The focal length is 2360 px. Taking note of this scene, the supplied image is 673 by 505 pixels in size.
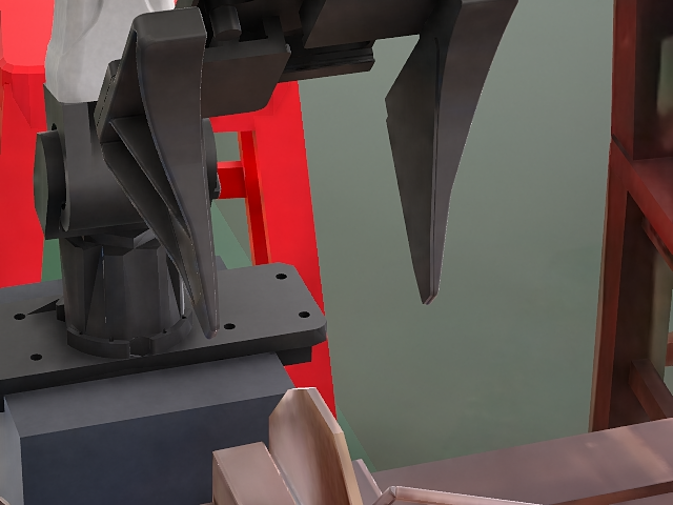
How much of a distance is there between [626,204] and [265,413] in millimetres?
796

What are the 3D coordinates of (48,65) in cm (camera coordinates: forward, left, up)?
(112.3, 13.7, 8.9)

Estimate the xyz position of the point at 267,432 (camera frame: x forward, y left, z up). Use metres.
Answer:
(1.181, 0.034, -0.090)

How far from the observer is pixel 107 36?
109.2 cm

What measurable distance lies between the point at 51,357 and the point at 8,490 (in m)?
0.076

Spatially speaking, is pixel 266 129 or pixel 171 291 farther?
pixel 266 129

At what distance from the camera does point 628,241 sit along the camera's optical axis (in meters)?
1.935

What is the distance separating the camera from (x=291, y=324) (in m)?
1.206

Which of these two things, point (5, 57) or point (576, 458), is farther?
point (5, 57)

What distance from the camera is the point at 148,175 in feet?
2.576

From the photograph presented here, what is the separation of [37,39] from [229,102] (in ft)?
4.164

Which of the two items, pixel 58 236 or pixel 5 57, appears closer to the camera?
pixel 58 236

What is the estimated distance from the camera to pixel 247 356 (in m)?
1.201

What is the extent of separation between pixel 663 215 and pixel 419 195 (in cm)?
103.8

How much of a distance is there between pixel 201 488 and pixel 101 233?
0.458ft

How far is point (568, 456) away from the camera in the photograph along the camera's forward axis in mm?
1045

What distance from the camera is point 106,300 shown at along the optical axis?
3.817 feet

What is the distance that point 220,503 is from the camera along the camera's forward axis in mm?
998

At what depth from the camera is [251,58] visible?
78.1cm

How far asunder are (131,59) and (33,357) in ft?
1.498

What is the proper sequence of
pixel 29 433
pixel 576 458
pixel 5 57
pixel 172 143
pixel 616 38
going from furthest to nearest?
pixel 5 57 → pixel 616 38 → pixel 29 433 → pixel 576 458 → pixel 172 143

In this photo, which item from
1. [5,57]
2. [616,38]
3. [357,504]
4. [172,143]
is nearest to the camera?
[172,143]

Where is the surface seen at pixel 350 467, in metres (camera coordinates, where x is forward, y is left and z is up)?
(0.908, -0.005, -0.083)
